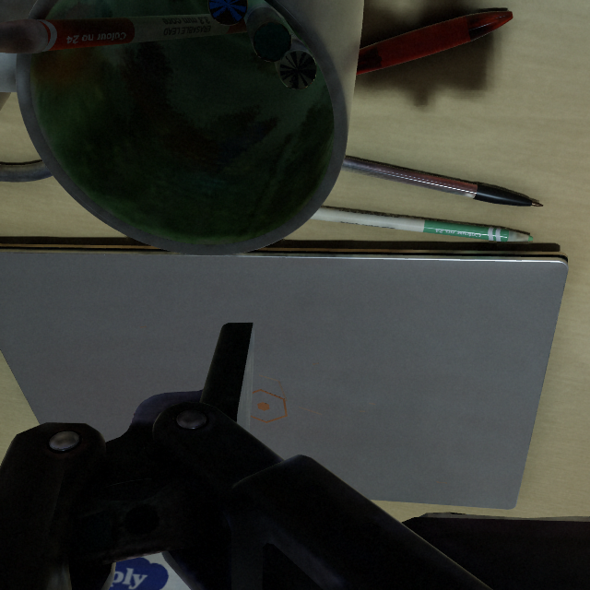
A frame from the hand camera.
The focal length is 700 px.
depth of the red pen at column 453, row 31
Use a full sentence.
The distance from the camera to the red pen at column 453, row 31 is 29 cm.
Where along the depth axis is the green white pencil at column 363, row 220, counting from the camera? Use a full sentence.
The green white pencil at column 363, row 220 lies at roughly 36 cm from the camera.
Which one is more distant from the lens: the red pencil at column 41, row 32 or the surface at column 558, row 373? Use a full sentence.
In terms of distance to the camera, between the red pencil at column 41, row 32 and the surface at column 558, row 373 the larger belongs to the surface at column 558, row 373.
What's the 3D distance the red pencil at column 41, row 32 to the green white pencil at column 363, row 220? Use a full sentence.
The actual distance between the red pencil at column 41, row 32 and the green white pencil at column 363, row 220 is close to 23 cm.
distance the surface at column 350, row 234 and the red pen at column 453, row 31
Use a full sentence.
The red pen at column 453, row 31 lies at a distance from the surface at column 350, row 234 of about 12 cm.
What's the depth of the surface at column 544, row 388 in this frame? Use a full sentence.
The distance between the lens and the surface at column 544, row 388 is 44 cm.
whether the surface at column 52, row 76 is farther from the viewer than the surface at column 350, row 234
no
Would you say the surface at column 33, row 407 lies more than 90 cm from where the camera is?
no
